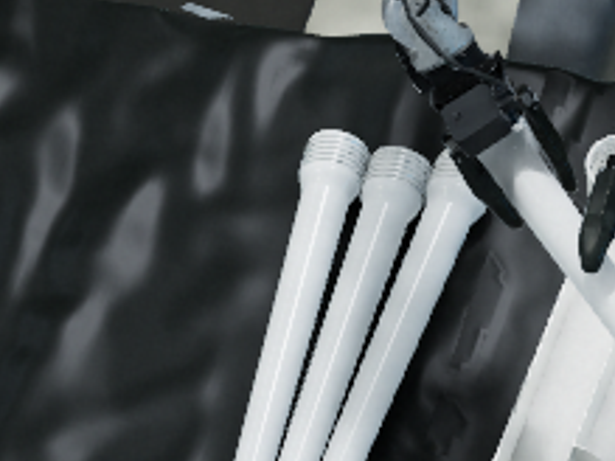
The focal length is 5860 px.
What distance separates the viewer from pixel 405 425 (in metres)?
4.710

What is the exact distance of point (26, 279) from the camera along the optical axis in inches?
190.12

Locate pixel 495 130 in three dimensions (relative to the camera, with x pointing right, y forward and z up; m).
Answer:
(0.144, 4.484, 0.076)

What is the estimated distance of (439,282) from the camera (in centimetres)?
475.5

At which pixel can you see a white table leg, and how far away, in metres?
(313,243), 4.774 metres

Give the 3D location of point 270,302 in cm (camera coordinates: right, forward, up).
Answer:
(-3.0, 479.3, -5.9)

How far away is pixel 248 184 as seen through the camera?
4866mm

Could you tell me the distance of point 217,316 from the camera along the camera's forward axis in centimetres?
478.9

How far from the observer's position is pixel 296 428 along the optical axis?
4.680 meters

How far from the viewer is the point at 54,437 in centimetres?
472.8

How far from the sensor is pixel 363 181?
481.3 cm
